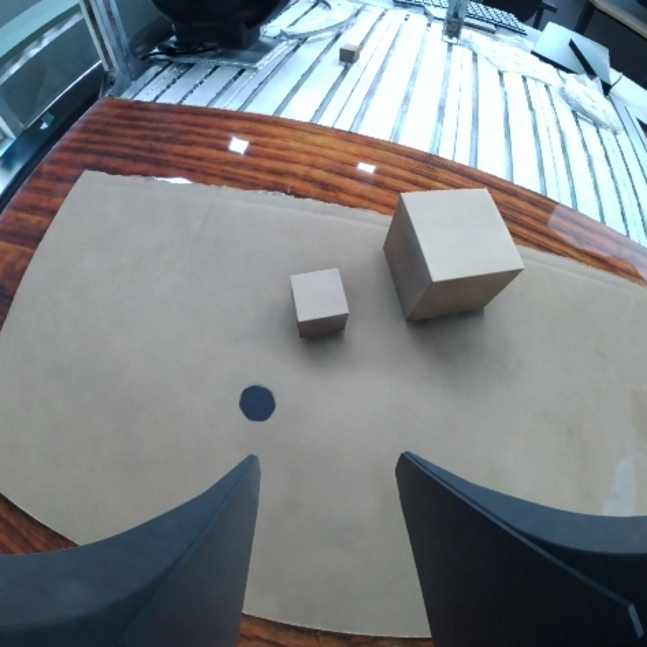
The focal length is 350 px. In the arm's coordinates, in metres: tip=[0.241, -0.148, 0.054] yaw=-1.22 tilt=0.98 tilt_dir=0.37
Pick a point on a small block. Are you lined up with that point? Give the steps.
Small block: pixel (319, 289)
Where the gripper would land if it went straight down: (320, 456)
Error right in the picture ≈ 0.000 m
Error up in the picture ≈ 0.092 m
Picture right, in the arm's axes = (cos(yaw), sin(yaw)) = (cos(-1.22), sin(-1.22)) = (0.344, -0.939)
Picture up, in the arm's axes = (-sin(yaw), cos(yaw)) = (0.939, 0.344)
Move = error right × picture right + error up × picture up = 0.000 × (0.344, -0.939) + 0.092 × (0.939, 0.344) = (0.086, 0.032) m
Target = tip + move = (0.241, -0.148) + (0.086, 0.032) = (0.327, -0.116) m
Distance to move = √(0.086² + 0.032²) = 0.092 m
Lined up (within 0.02 m)? 0.092 ≥ 0.02, so no
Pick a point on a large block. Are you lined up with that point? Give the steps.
Large block: pixel (450, 275)
Where the gripper would land if it went straight down: (320, 456)
Error right in the picture ≈ 0.065 m
Error up in the picture ≈ 0.085 m
Picture right, in the arm's axes = (cos(yaw), sin(yaw)) = (cos(-1.22), sin(-1.22)) = (0.344, -0.939)
Picture up, in the arm's axes = (-sin(yaw), cos(yaw)) = (0.939, 0.344)
Move = error right × picture right + error up × picture up = 0.065 × (0.344, -0.939) + 0.085 × (0.939, 0.344) = (0.102, -0.032) m
Target = tip + move = (0.241, -0.148) + (0.102, -0.032) = (0.343, -0.180) m
Distance to move = √(0.102² + (-0.032)²) = 0.107 m
Lined up (within 0.02 m)? 0.107 ≥ 0.02, so no
